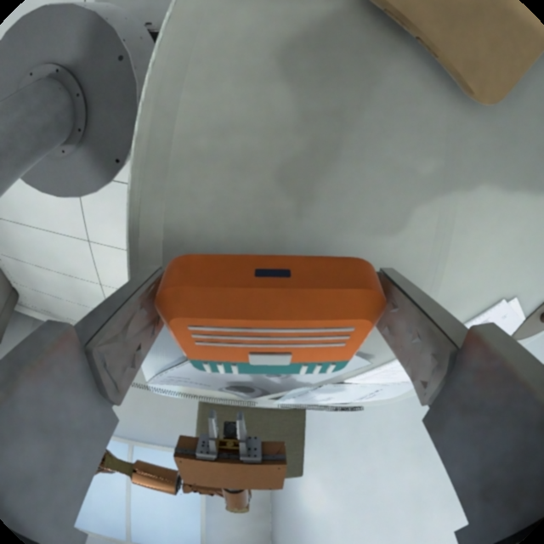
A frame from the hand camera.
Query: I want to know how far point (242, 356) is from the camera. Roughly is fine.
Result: about 7 cm
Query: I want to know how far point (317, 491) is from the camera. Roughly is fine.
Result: about 123 cm
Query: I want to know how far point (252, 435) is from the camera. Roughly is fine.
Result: about 62 cm
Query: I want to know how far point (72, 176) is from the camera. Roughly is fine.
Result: about 49 cm
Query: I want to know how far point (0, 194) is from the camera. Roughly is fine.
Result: about 24 cm
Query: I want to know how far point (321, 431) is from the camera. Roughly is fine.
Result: about 144 cm
